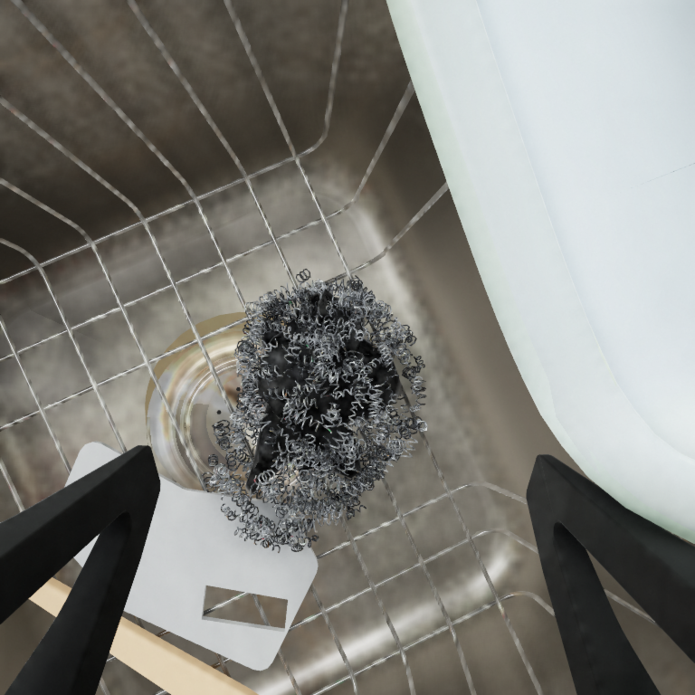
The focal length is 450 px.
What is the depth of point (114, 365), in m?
0.252
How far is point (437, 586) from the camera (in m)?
0.256
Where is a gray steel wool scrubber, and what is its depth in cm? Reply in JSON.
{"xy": [304, 393], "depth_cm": 16.4}
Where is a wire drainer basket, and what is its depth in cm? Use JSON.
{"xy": [133, 5], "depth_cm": 12.1}
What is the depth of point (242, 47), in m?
0.163
